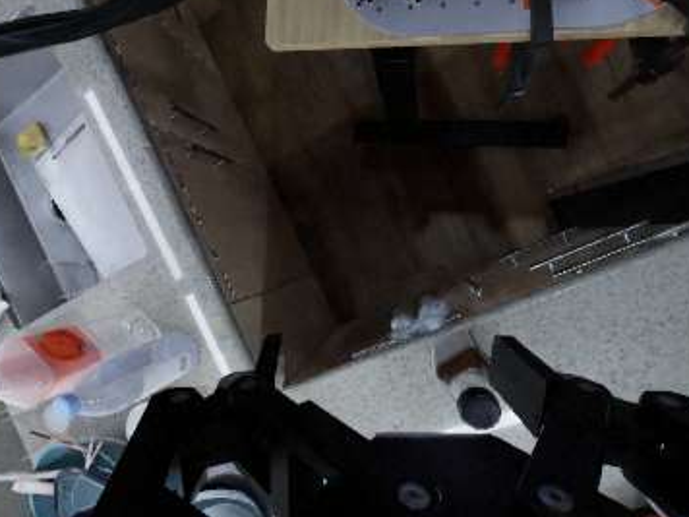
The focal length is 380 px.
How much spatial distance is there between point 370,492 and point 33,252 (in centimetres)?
114.2

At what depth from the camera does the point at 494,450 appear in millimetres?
89

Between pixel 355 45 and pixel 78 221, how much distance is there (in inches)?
30.44

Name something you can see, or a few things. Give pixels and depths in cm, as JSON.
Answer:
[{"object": "brown kitchen cabinet", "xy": [515, 264], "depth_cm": 104.6}, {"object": "clear water bottle", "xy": [142, 370], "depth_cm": 52.5}]

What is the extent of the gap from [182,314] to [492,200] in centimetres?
112.5

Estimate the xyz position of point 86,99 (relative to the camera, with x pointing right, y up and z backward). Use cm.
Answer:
(-49.6, 29.1, -68.8)

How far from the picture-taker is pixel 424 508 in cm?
6.3

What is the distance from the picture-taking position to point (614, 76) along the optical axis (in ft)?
4.342

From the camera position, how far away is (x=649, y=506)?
55.1 centimetres

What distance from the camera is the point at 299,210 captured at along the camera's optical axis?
59.70 inches

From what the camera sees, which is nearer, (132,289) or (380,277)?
(132,289)

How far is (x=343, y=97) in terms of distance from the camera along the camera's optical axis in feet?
4.820

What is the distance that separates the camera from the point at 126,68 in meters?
0.794

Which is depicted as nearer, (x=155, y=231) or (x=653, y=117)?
(x=155, y=231)

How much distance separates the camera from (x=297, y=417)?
0.279 feet

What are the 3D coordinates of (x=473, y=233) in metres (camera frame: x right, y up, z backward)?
(0.437, 0.073, -1.410)

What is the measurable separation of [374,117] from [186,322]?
3.533 ft

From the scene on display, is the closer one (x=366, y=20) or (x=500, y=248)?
(x=366, y=20)
